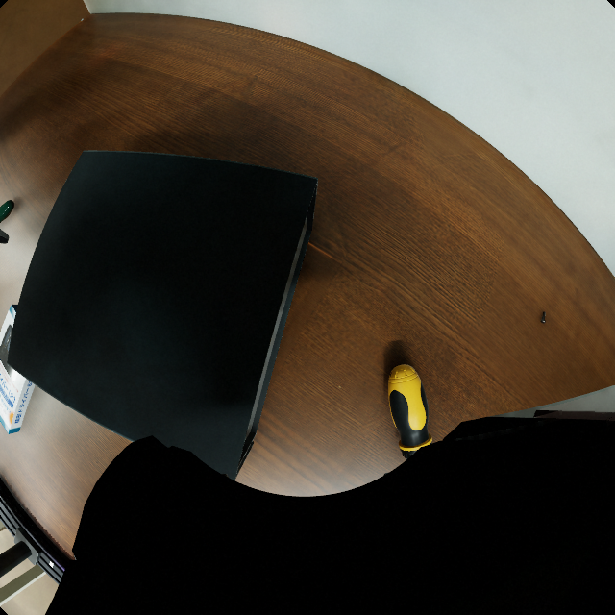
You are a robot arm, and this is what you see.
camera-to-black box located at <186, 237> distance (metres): 0.160
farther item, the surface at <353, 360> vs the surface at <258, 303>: surface at <353, 360>
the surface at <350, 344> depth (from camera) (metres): 0.238
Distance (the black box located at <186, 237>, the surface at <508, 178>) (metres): 0.344
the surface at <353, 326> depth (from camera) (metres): 0.240
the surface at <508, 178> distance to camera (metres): 0.268
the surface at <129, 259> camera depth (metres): 0.157
